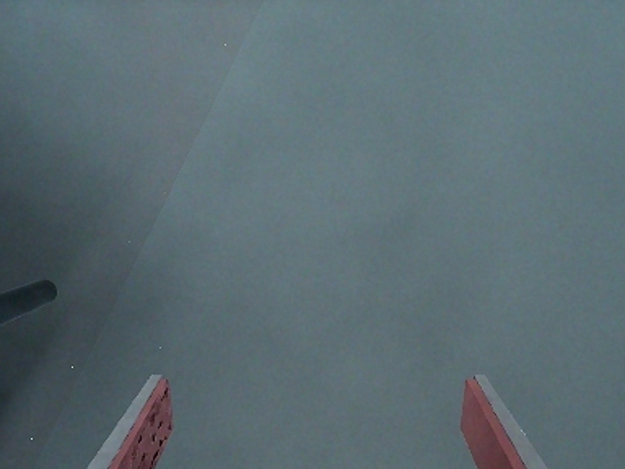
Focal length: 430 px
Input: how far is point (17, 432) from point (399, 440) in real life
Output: Roughly 42.8 cm
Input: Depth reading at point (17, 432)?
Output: Roughly 47.2 cm
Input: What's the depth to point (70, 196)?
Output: Roughly 45.9 cm
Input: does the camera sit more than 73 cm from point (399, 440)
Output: No
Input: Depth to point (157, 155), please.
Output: Roughly 46.4 cm
